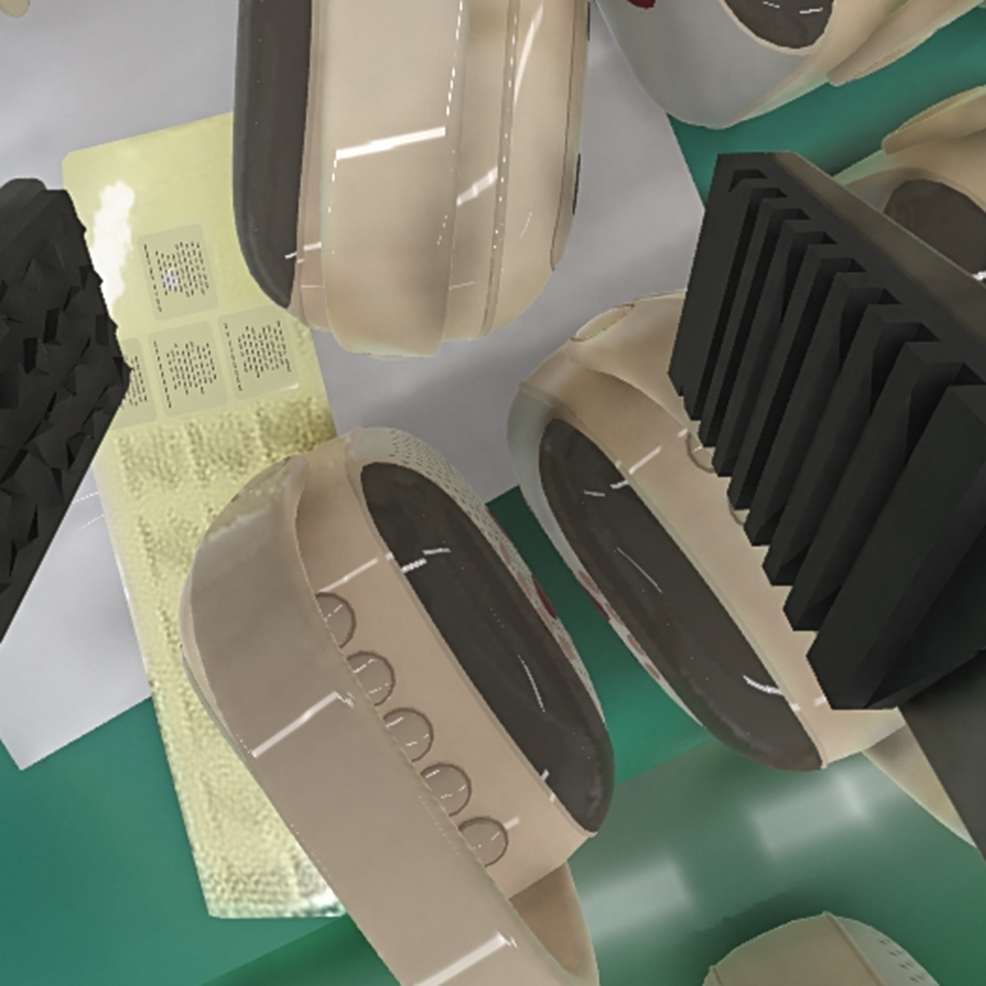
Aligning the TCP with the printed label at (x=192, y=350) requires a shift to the left.
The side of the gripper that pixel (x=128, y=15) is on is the left.
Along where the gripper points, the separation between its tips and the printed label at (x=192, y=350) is 120 millimeters.
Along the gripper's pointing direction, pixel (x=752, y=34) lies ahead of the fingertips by 104 millimeters.
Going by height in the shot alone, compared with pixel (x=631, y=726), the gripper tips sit higher.
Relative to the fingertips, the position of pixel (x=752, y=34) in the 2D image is higher.
